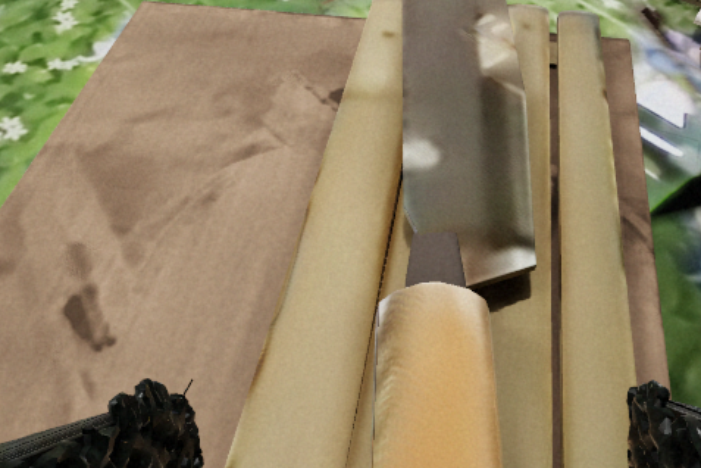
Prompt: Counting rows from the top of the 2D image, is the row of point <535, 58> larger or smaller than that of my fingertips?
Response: Smaller

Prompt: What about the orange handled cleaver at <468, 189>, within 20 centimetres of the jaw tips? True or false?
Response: True

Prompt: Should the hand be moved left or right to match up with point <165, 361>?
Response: Left

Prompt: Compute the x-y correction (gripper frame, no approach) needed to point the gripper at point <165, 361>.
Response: Left: 7.6 centimetres, down: 4.0 centimetres

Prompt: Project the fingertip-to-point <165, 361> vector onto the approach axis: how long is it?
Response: 9.8 centimetres

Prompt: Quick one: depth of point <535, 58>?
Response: 27.0 centimetres

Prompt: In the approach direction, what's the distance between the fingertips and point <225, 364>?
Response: 9.8 centimetres

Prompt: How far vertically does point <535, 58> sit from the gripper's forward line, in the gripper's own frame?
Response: Up: 5.1 centimetres

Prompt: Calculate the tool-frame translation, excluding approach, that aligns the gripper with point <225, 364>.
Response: Left: 5.7 centimetres, down: 4.0 centimetres

